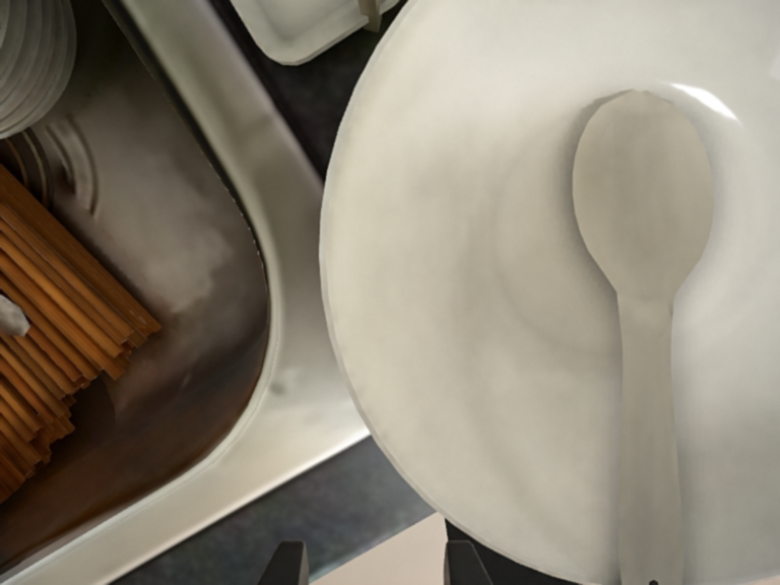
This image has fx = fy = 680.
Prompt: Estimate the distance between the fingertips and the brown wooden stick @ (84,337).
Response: About 29.1 centimetres.

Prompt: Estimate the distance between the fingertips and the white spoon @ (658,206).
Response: About 11.7 centimetres.

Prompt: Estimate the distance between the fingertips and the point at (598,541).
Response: About 7.5 centimetres.

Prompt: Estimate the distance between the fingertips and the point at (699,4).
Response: About 14.6 centimetres.

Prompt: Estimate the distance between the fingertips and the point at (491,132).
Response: About 11.1 centimetres.

